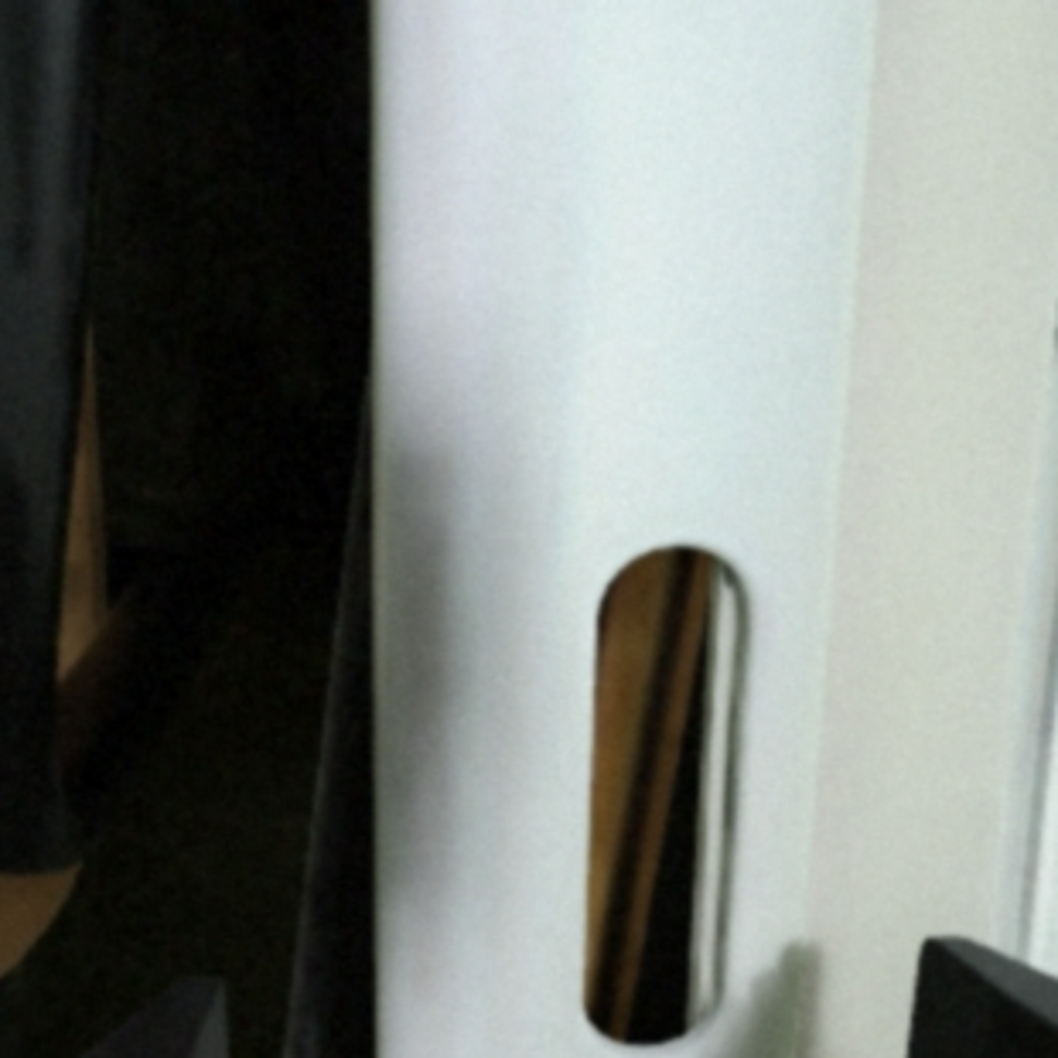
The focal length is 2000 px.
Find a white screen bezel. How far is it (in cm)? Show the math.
Position in the image: (677, 250)
Edge pixels: (372, 655), (825, 655)
Size in the image = 825 − 372 = 453 px
Physical size ≈ 3.2 cm
Distance = focal length × physical size ÷ size in the image = 2000 × 3.2 ÷ 453 = 14.1 cm
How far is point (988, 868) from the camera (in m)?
0.153
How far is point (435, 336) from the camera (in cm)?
13.0
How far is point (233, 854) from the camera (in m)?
0.958
